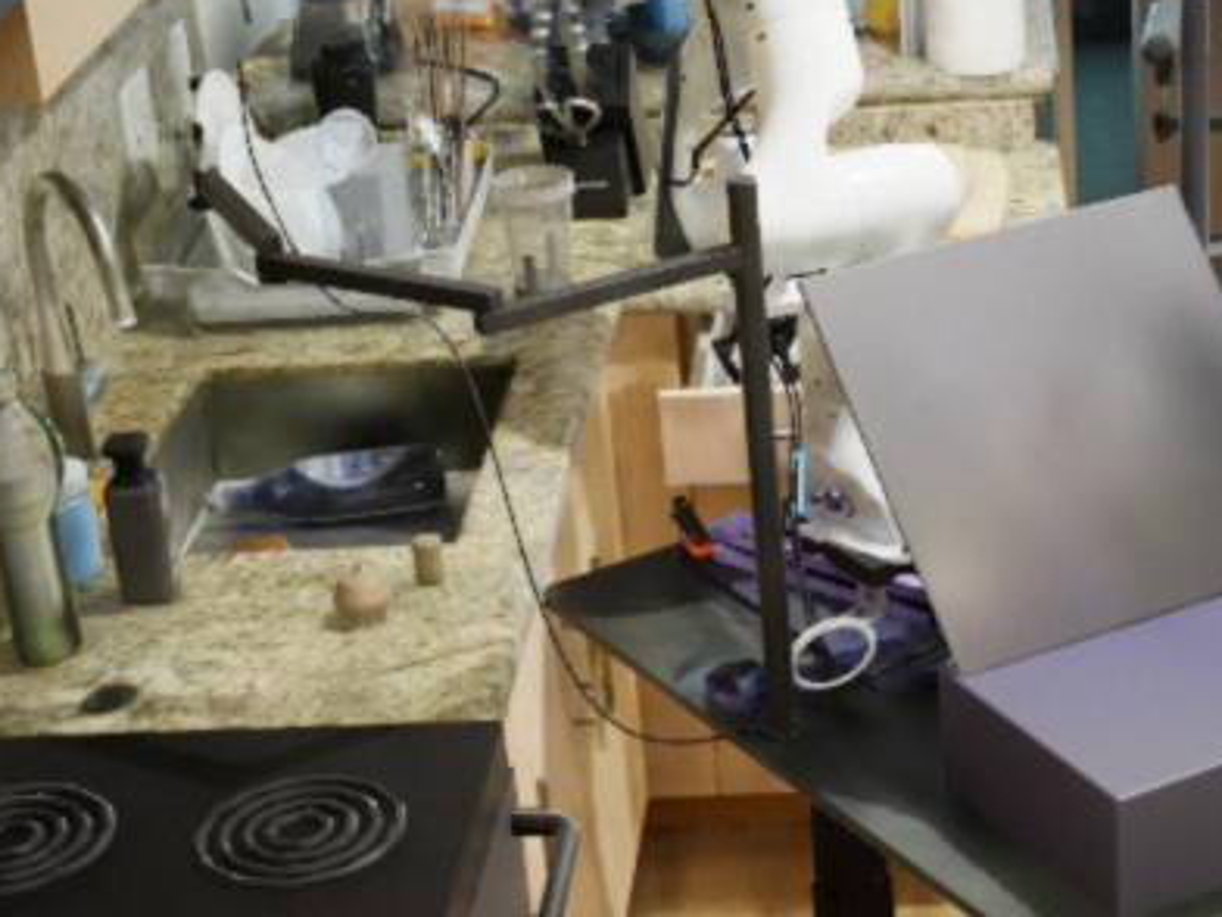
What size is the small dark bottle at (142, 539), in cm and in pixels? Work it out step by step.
Actual size ≈ 15.1 cm
Opposite edges: (128, 459), (154, 604)
Size in the image = √((154 - 128)² + (604 - 459)²) = 147 px
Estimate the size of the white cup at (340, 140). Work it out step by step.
Actual size ≈ 7.5 cm
Opposite edges: (315, 140), (377, 140)
Size in the image = 377 - 315 = 62 px
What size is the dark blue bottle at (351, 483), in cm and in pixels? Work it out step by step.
Actual size ≈ 28.3 cm
Opposite edges: (206, 502), (445, 472)
Size in the image = √((445 - 206)² + (502 - 472)²) = 241 px
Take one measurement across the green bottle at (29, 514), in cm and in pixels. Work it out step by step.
Actual size ≈ 26.2 cm
Opposite edges: (17, 399), (45, 667)
Size in the image = √((45 - 17)² + (667 - 399)²) = 269 px
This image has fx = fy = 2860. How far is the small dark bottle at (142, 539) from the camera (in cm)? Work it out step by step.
Depth = focal length × actual size / size in the image = 2860 × 15.1 / 147 = 293.8 cm
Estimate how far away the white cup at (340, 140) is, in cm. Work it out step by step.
Depth = focal length × actual size / size in the image = 2860 × 7.5 / 62 = 346.0 cm
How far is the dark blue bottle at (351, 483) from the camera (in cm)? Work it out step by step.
Depth = focal length × actual size / size in the image = 2860 × 28.3 / 241 = 335.8 cm
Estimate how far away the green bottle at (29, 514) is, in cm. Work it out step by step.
Depth = focal length × actual size / size in the image = 2860 × 26.2 / 269 = 278.6 cm
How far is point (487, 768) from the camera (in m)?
2.484
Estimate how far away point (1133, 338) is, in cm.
274.9
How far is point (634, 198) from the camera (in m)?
3.891
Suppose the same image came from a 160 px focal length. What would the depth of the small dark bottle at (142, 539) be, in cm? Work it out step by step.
Depth = focal length × actual size / size in the image = 160 × 15.1 / 147 = 16.4 cm
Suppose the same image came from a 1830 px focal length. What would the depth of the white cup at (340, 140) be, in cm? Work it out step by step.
Depth = focal length × actual size / size in the image = 1830 × 7.5 / 62 = 221.4 cm
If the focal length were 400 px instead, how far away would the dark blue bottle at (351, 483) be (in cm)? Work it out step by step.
Depth = focal length × actual size / size in the image = 400 × 28.3 / 241 = 47.0 cm
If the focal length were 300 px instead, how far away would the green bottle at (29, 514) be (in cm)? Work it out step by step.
Depth = focal length × actual size / size in the image = 300 × 26.2 / 269 = 29.2 cm
